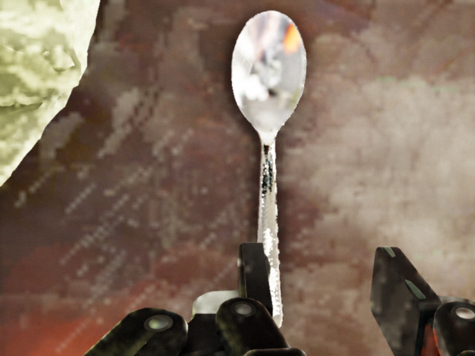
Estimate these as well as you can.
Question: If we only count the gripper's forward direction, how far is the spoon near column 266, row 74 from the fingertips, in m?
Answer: about 0.075 m

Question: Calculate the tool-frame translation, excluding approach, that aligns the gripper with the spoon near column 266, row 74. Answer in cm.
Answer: 1.0 cm left, then 5.2 cm up

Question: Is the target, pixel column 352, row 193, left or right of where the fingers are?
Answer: right

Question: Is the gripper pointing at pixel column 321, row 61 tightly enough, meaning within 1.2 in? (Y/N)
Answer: N

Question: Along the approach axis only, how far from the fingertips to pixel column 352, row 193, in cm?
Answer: about 6.9 cm

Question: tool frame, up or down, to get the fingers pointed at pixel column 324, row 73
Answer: up

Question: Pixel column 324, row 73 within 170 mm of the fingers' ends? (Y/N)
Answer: Y

